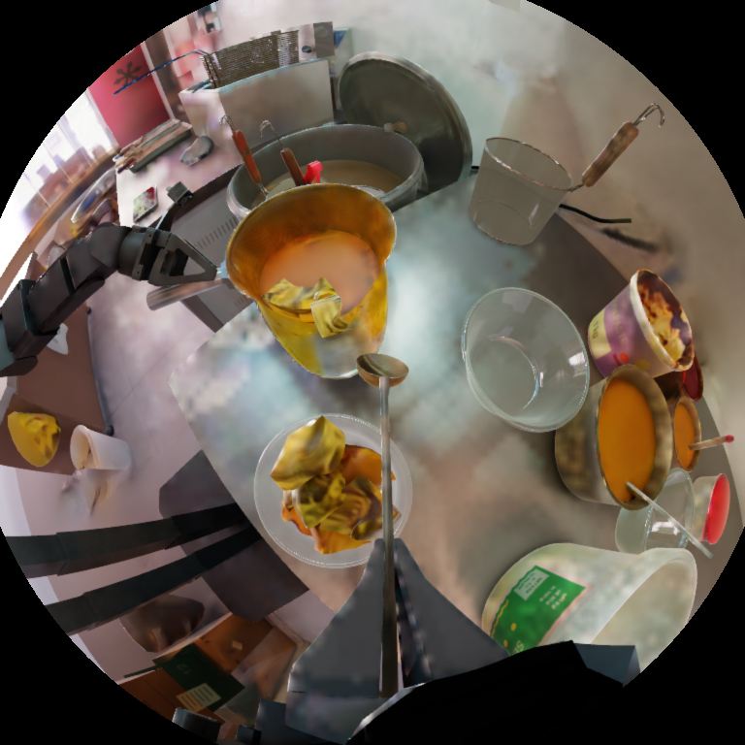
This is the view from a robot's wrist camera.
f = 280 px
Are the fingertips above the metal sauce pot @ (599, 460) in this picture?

No.

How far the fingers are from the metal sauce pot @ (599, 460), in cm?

Looks like 24.3 cm.

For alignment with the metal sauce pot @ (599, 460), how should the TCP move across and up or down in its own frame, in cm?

The alignment correction needed for the metal sauce pot @ (599, 460) in gripper coordinates is 22.3 cm to the right and 3.6 cm down.

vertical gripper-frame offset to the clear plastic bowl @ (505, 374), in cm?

Offset is 1.2 cm up.

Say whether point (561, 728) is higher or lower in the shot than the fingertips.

In the shot, point (561, 728) appears lower than the fingertips.

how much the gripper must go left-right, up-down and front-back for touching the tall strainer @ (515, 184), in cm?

You'd move 19.5 cm to the right, 28.1 cm up and 27.0 cm forward.

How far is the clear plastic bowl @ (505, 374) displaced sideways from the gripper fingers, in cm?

Should be 16.7 cm to the right.

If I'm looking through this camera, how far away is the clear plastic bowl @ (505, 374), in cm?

33.4 cm or so.

